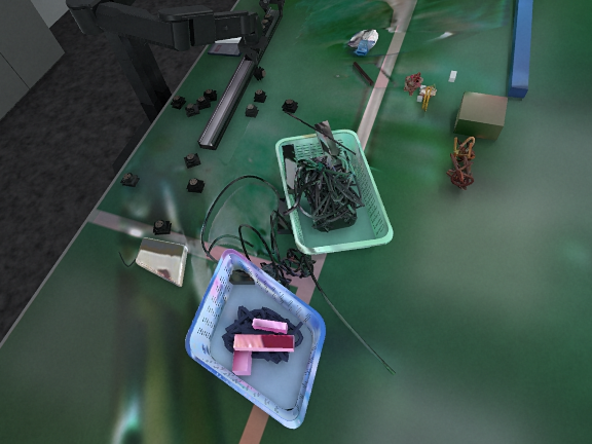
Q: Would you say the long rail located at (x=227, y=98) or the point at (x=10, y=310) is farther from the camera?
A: point at (x=10, y=310)
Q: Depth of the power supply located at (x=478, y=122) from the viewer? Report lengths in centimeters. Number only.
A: 133
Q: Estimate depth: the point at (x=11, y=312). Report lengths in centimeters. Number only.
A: 203
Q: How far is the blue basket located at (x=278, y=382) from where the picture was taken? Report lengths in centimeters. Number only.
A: 102
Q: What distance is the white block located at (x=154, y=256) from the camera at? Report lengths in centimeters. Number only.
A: 122
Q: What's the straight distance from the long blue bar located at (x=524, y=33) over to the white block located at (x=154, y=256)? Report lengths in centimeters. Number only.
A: 162
